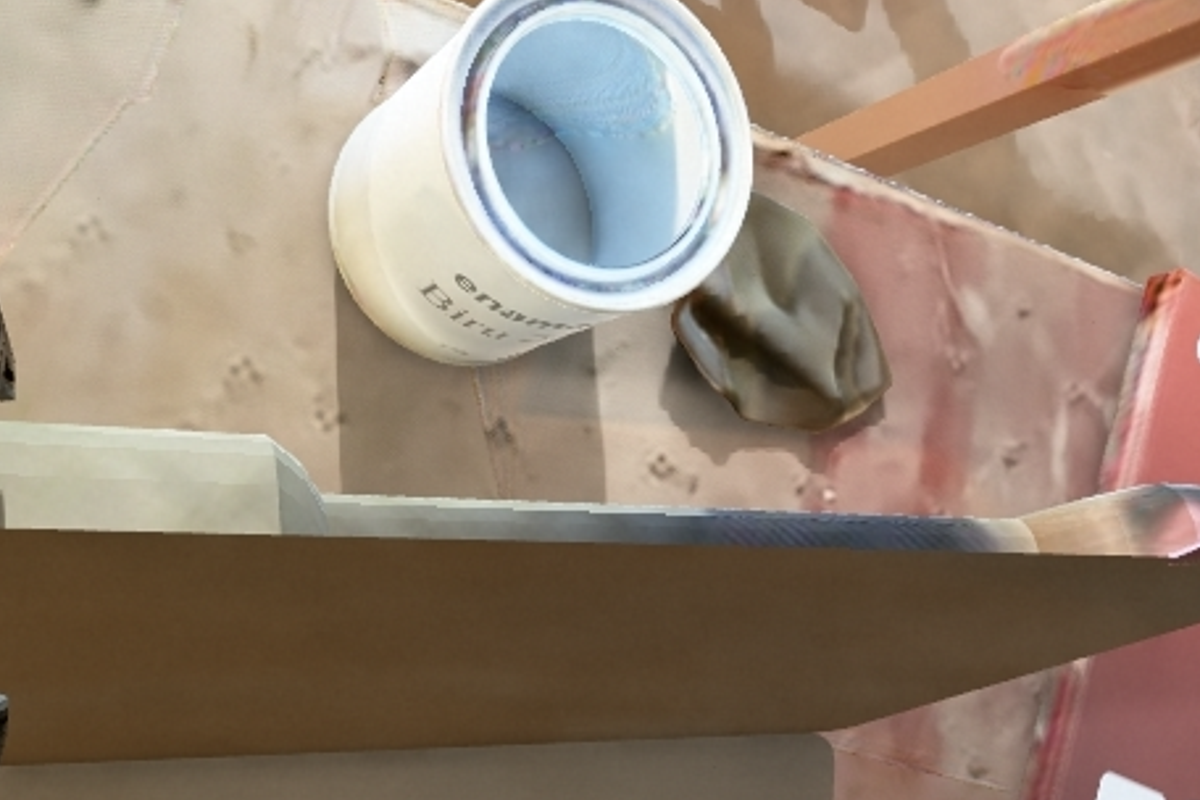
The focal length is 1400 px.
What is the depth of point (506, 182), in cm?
54.4
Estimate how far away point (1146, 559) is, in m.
0.292
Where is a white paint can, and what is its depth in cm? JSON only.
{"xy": [496, 225], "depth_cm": 43.1}
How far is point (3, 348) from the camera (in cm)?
18.4
